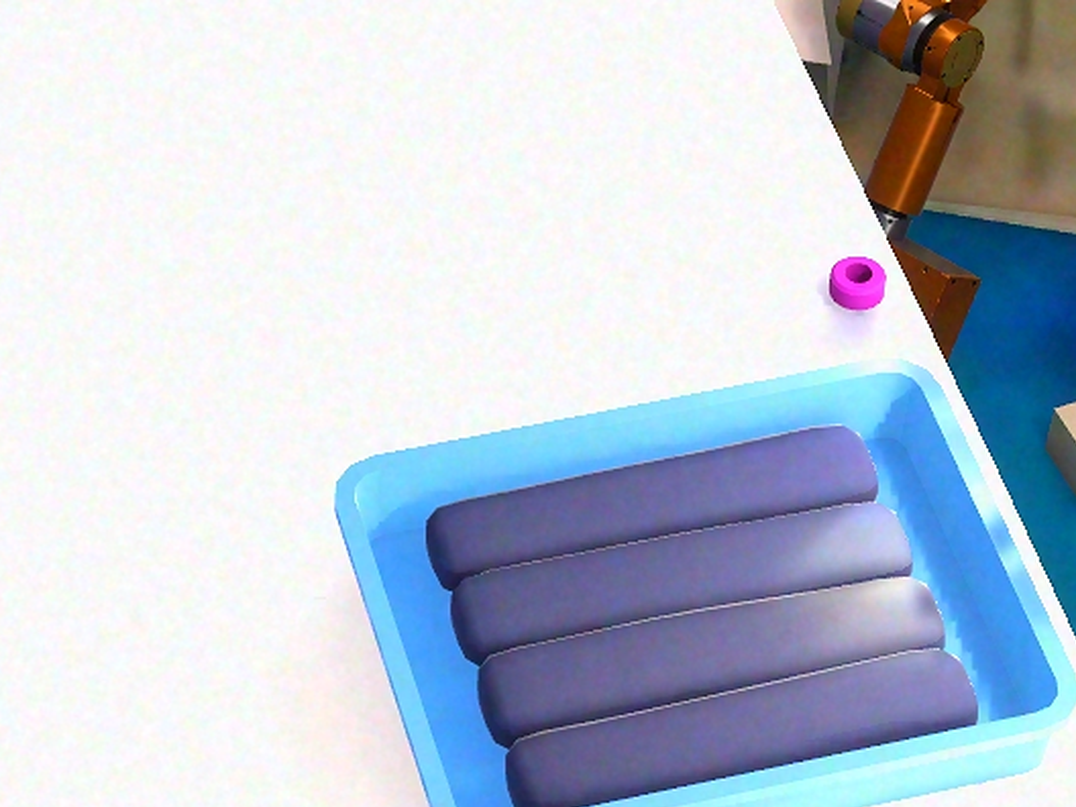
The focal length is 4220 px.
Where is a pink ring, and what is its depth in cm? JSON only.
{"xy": [854, 292], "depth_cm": 237.1}
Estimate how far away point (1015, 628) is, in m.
2.179
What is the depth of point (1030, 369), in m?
3.026
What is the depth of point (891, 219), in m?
2.887
